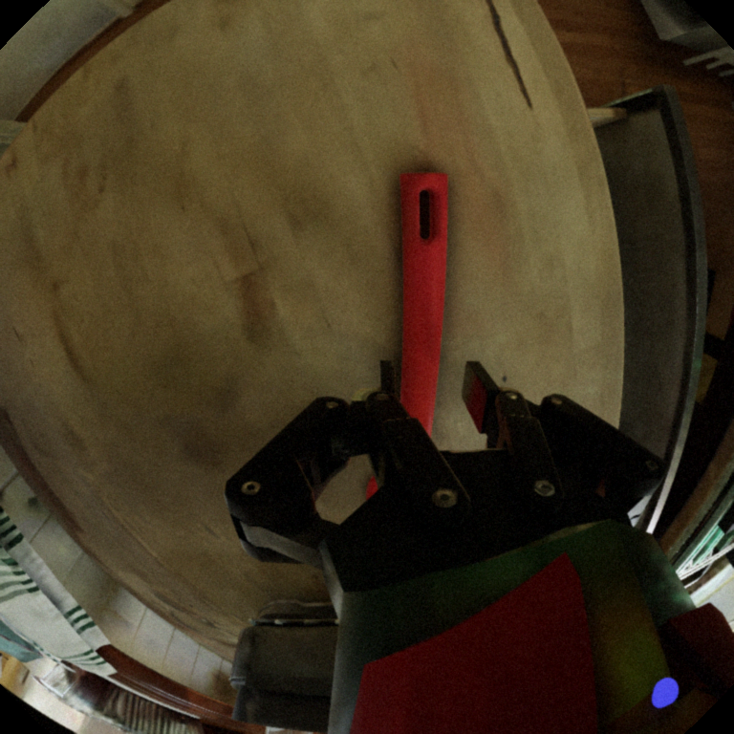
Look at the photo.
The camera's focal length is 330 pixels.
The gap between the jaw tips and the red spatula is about 39 mm.
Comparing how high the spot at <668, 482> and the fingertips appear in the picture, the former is lower.
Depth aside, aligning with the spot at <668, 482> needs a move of 364 mm right and 184 mm down.
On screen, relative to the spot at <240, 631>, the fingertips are higher.
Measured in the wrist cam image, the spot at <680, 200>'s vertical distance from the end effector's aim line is 138 mm up.
